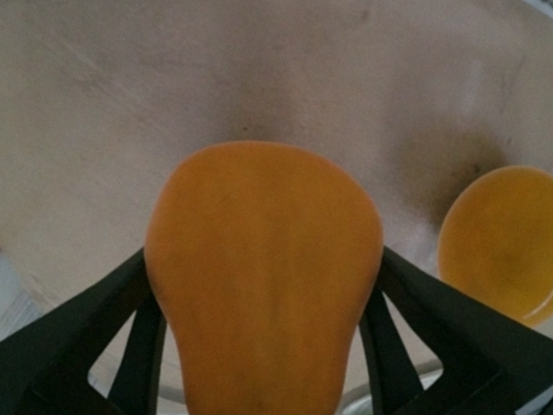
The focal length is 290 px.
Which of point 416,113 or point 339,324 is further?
point 416,113

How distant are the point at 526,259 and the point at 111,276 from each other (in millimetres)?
130

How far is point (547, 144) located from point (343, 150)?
0.409 ft

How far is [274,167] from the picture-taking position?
6.5cm

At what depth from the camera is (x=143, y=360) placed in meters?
0.074

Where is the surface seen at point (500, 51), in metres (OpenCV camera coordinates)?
(0.104, -0.067, 0.090)

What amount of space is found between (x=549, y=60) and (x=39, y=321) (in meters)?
0.214

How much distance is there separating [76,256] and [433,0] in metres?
0.285

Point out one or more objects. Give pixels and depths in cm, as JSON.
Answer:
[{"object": "orange pear", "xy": [297, 287], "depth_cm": 5.4}]

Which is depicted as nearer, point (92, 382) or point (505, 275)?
point (505, 275)

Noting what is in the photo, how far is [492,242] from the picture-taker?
8.5cm

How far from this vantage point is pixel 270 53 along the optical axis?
0.346 ft

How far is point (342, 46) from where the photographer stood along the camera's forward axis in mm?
101

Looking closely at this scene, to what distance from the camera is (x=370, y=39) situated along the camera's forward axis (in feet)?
0.321

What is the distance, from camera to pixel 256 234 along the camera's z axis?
0.057 meters

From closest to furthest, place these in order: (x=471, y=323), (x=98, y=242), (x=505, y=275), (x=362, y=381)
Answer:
(x=471, y=323), (x=505, y=275), (x=98, y=242), (x=362, y=381)

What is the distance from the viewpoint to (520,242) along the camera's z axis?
7.6 centimetres

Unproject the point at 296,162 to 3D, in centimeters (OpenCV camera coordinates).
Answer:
(0.5, -1.1, 6.8)
